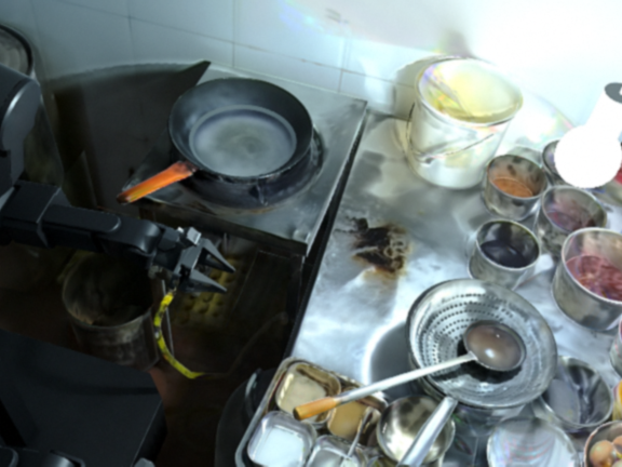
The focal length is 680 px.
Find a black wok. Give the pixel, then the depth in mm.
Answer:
(251,115), 1641 mm

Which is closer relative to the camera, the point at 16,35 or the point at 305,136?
the point at 305,136

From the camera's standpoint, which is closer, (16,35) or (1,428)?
(1,428)

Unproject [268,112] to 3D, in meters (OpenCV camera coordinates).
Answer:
(-0.102, -0.288, 1.636)

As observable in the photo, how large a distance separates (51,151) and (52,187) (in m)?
0.811

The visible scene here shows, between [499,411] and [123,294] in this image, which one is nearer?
[499,411]

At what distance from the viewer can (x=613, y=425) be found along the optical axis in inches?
47.61

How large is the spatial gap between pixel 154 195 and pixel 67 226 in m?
0.276

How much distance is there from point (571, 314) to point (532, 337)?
8.63 inches

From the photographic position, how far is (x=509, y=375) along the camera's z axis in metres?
1.260

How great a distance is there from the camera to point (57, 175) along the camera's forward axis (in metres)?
2.129

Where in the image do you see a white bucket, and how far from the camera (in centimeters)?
(469, 97), 172.9 centimeters

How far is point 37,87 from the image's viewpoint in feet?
3.474

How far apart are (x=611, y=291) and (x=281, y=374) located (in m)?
0.731

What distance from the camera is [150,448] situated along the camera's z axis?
1812 mm

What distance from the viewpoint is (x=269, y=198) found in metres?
1.521

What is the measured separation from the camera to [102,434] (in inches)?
67.97

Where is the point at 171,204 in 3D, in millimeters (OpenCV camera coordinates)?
(-308, -63, 1500)

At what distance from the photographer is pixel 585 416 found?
129.7 centimetres
